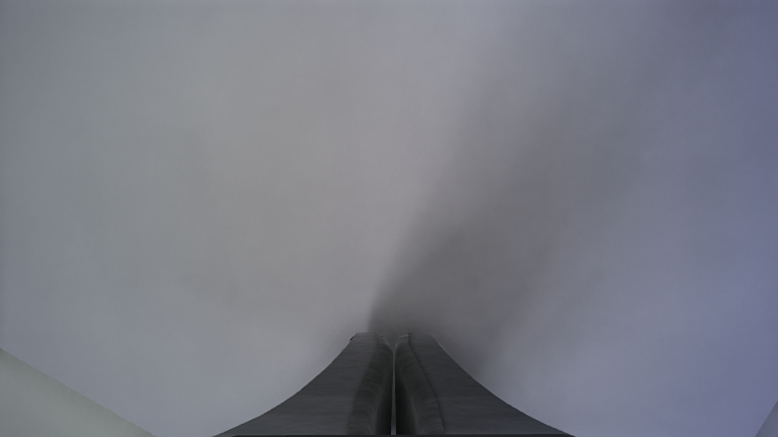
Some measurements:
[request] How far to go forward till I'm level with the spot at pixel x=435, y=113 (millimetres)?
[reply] 8
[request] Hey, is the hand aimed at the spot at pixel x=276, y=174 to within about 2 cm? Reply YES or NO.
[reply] NO
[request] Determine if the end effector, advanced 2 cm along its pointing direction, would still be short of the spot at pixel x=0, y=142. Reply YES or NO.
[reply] NO
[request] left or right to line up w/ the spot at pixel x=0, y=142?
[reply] left
